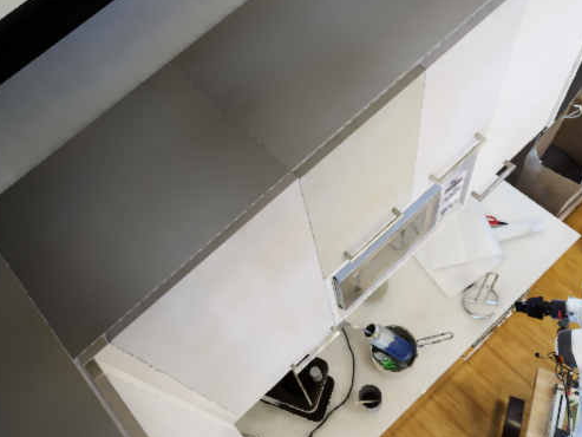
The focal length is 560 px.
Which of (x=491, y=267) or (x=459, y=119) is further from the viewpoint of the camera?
(x=491, y=267)

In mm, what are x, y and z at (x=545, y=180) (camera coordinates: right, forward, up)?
(1047, 2351, 158)

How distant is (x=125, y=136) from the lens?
0.994 metres

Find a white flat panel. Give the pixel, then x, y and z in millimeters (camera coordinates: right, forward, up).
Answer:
[163, 436], at (-192, 831, -328)

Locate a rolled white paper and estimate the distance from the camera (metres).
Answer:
(533, 222), 2.267 metres

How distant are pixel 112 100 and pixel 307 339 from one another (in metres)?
0.877

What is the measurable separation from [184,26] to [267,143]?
0.977 ft

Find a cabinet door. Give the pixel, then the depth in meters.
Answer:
(359, 203), 1.169 meters

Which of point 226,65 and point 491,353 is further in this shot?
point 491,353

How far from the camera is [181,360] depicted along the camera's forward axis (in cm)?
106.2

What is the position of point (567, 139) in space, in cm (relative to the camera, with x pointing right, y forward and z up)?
(136.1, 282.6, 38.7)

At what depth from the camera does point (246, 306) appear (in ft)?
3.642

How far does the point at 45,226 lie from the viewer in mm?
934

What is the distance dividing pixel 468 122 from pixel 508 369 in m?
2.037

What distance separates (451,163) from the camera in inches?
56.44

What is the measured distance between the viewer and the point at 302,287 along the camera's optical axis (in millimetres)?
1271

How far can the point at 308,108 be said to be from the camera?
0.965 metres

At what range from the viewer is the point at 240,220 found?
0.889m

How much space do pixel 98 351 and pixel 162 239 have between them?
19.7cm

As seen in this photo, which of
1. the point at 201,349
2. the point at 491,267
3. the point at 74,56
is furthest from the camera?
the point at 491,267
